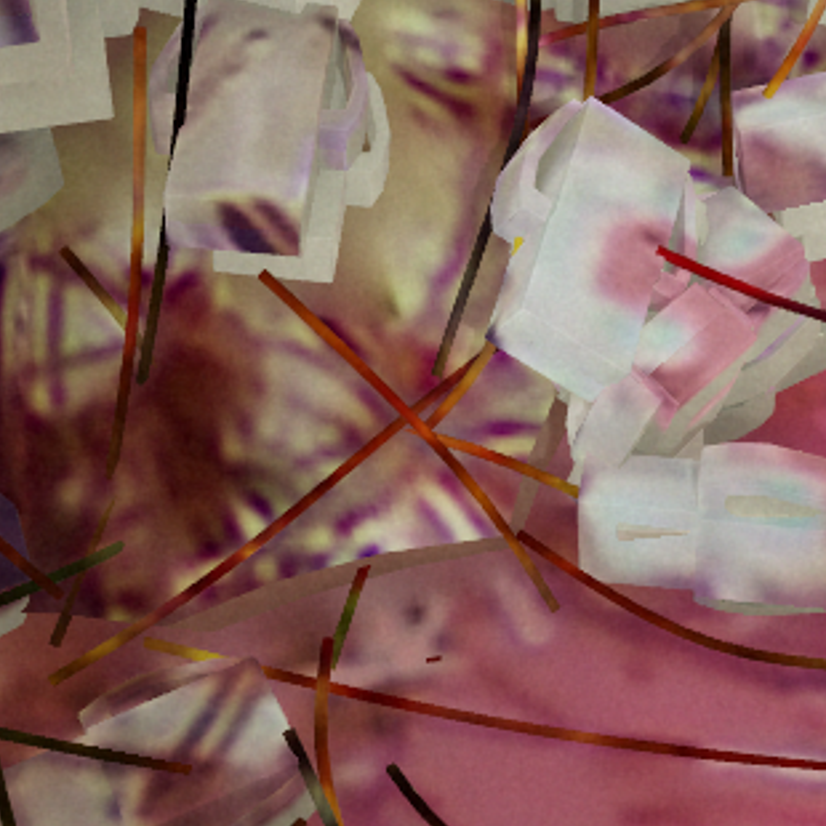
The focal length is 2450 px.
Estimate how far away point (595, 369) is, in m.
0.232
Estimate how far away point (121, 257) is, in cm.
24.0
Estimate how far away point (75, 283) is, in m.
0.240
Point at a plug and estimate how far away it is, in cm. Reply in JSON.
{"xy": [222, 185], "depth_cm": 22.4}
